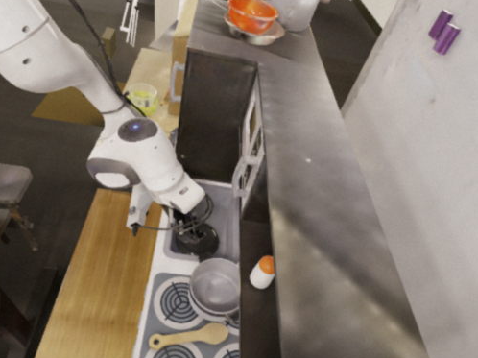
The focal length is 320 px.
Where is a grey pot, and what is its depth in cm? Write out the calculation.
Position in the image: (205, 293)
Endpoints: (213, 257), (213, 321)
Size in pixels = 321 - 257 = 64 px
Physical size ≈ 13.2 cm
Depth = focal length * physical size / size in pixels = 320 * 13.2 / 64 = 66.0 cm
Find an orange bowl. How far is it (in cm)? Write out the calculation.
Position in the image: (251, 12)
Endpoints: (229, 7), (273, 22)
Size in pixels = sqrt((273 - 229)^2 + (22 - 7)^2) = 46 px
Physical size ≈ 9.7 cm
Depth = focal length * physical size / size in pixels = 320 * 9.7 / 46 = 67.5 cm
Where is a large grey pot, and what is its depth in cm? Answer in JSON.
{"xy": [296, 17], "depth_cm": 74.3}
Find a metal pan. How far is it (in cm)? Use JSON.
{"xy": [264, 36], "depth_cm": 66.3}
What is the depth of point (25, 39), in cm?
42.8
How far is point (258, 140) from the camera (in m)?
0.534
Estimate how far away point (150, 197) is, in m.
0.707
